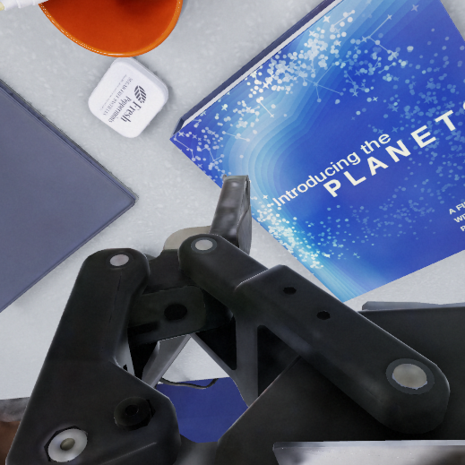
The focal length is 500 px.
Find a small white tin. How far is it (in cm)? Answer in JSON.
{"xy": [112, 97], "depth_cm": 40.0}
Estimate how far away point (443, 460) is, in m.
0.05
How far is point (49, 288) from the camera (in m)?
0.59
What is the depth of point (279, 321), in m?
0.09
